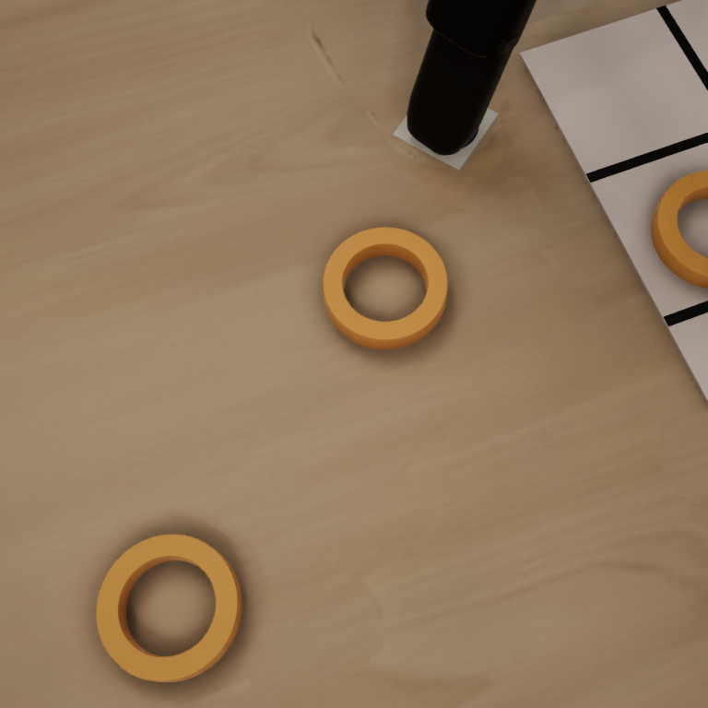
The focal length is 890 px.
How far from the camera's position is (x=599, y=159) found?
1.047 feet

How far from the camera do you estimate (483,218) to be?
1.033ft

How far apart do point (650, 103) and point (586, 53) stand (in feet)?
0.103

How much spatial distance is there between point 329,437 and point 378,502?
0.026 meters

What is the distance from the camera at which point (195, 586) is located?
0.272 metres

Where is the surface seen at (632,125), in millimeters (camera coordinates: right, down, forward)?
(101, -83, 324)

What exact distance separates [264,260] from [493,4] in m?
0.112

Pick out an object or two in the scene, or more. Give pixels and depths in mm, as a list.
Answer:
- orange circle (395,330): 290 mm

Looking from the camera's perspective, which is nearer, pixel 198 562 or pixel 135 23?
pixel 198 562

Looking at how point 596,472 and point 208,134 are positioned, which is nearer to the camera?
point 596,472

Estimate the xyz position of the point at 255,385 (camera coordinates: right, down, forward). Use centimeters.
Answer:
(-3.2, 1.1, 29.5)

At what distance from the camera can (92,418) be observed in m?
0.292

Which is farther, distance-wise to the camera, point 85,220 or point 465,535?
point 85,220

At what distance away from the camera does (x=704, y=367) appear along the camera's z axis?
0.290 meters

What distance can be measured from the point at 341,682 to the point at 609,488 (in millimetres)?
102

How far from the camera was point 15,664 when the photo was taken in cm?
26.5

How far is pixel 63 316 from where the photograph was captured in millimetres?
305

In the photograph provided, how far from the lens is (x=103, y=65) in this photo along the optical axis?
1.124ft
